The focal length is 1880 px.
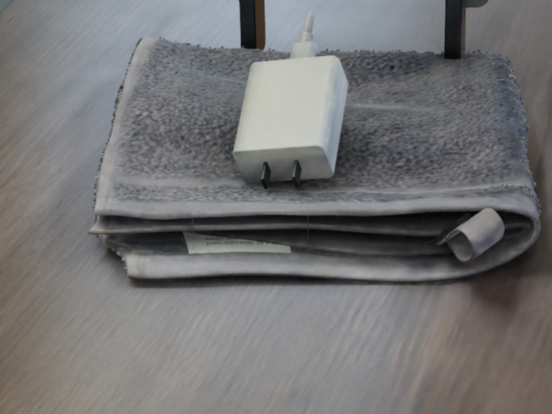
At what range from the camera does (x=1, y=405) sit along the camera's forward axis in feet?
2.099

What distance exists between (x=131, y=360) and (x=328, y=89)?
5.66 inches

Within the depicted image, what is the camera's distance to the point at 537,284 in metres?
0.706

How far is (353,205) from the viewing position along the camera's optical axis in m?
0.712

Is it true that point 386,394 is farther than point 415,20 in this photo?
No

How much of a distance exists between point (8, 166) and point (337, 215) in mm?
158

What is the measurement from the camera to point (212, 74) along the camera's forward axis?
0.828m

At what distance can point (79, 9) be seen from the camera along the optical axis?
0.959 meters

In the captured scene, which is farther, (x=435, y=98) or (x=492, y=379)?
(x=435, y=98)

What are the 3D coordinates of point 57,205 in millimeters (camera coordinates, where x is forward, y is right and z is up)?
(769, -89, 1)

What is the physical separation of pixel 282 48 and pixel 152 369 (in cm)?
28.8

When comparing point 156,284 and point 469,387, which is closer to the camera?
point 469,387

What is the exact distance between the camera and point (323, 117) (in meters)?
0.729

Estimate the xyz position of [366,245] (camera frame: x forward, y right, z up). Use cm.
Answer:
(72.2, 3.5, -1.5)

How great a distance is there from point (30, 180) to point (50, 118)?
0.060m

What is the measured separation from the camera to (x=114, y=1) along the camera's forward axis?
3.174ft

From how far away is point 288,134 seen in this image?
2.389ft
